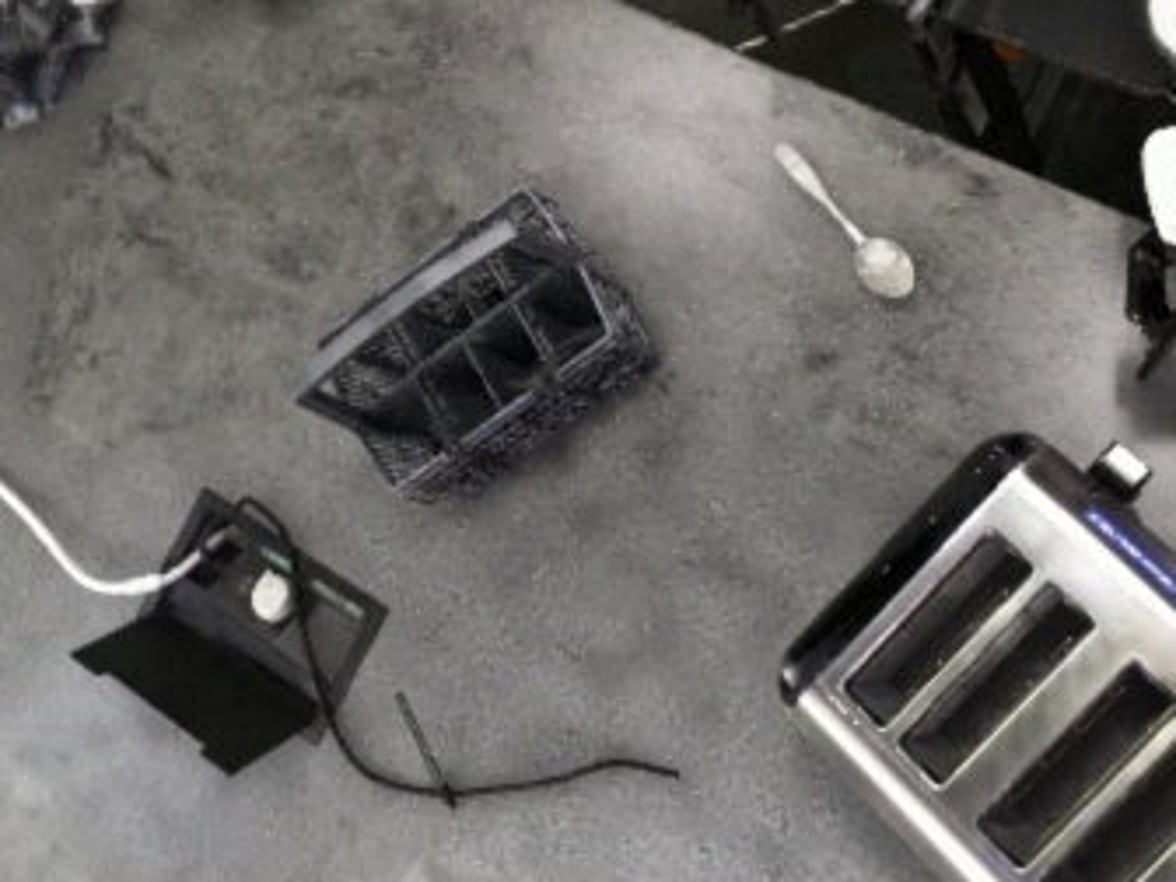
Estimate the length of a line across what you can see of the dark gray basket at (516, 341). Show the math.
True size: about 24.0 cm
Edge pixels: (363, 447), (605, 262)
Apparent size = sqrt((605 - 363)^2 + (447 - 262)^2) = 305 px
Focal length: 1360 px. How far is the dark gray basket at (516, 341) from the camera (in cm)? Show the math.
Depth = focal length * true size / apparent size = 1360 * 24.0 / 305 = 107.0 cm
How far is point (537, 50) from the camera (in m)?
1.210
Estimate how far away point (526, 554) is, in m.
1.136
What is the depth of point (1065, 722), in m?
0.799
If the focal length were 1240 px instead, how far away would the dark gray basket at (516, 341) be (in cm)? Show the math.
Depth = focal length * true size / apparent size = 1240 * 24.0 / 305 = 97.6 cm
